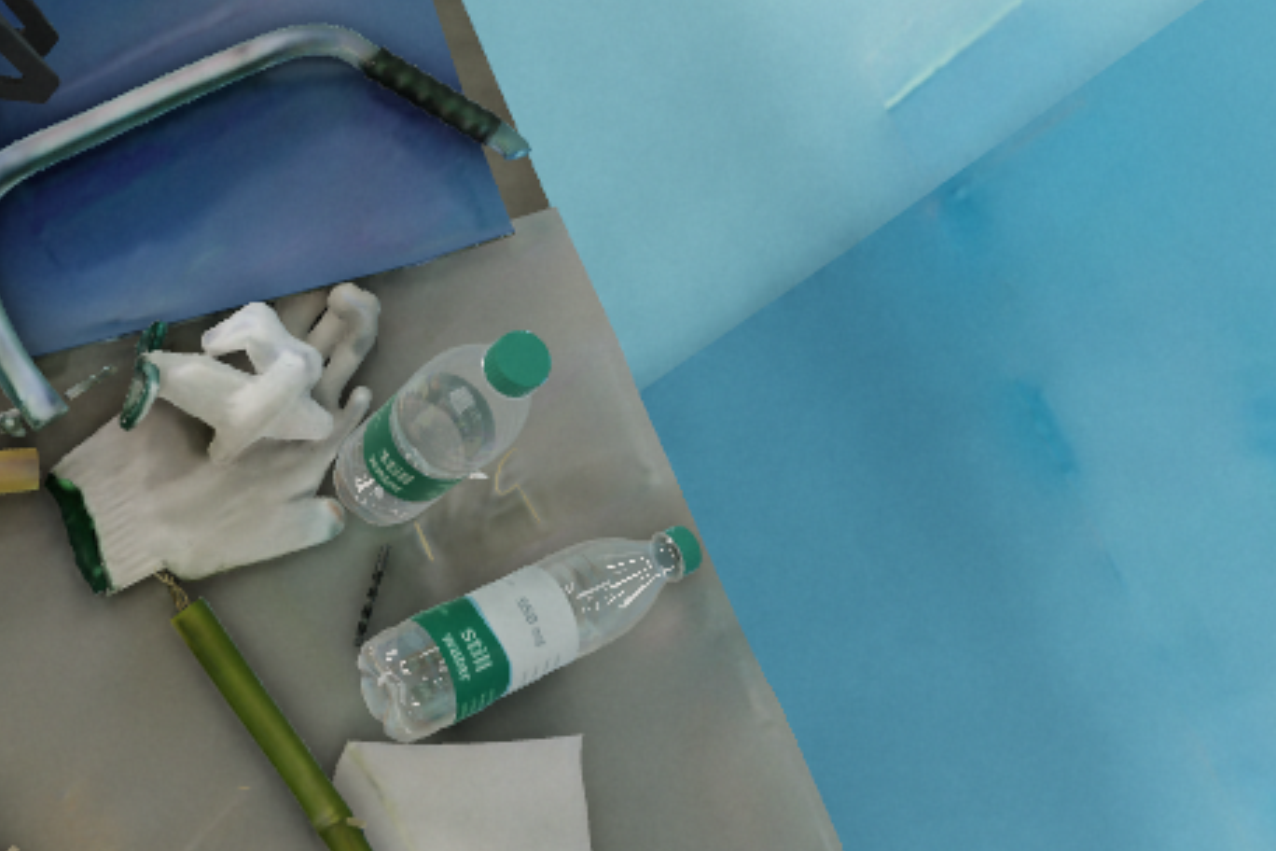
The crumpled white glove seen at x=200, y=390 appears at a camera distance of 84.5 centimetres.
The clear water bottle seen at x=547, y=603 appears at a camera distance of 87.2 centimetres.
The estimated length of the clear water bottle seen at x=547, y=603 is 20.9 centimetres.
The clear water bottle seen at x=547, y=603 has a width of 6.0 centimetres.
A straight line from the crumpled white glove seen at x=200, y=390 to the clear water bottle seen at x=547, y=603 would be 22.9 centimetres long.
